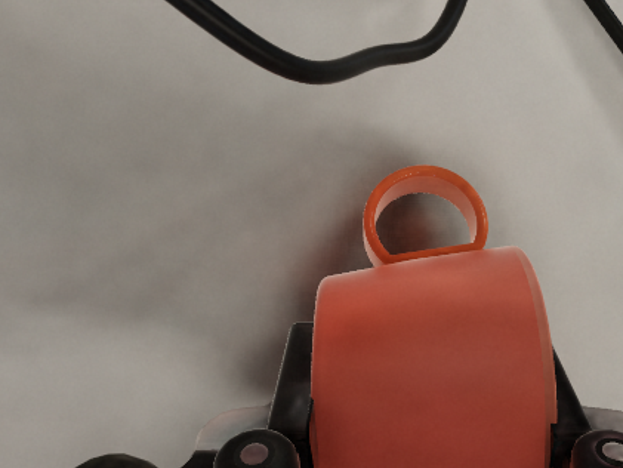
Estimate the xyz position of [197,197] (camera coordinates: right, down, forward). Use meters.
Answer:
(-0.025, -0.008, 0.151)

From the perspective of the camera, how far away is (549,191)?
0.162 meters

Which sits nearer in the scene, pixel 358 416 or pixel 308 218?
pixel 358 416

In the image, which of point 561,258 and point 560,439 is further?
point 561,258

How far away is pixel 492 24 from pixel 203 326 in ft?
0.319

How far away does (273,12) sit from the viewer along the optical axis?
149 millimetres

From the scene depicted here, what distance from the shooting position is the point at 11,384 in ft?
0.495

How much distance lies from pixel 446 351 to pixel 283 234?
0.184 feet

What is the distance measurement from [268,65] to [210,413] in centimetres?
8.9

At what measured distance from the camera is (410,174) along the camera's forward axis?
0.144m

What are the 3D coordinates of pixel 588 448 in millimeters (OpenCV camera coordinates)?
(41, 31, 95)

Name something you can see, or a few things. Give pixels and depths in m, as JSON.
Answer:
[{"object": "orange cup", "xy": [453, 394], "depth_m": 0.108}]

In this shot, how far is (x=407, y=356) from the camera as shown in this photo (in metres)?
0.112

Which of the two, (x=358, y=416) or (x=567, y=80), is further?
(x=567, y=80)

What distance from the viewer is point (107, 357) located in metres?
0.153

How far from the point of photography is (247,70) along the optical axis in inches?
5.89

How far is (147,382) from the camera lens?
15.5 cm

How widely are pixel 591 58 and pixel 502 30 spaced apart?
2.4 cm
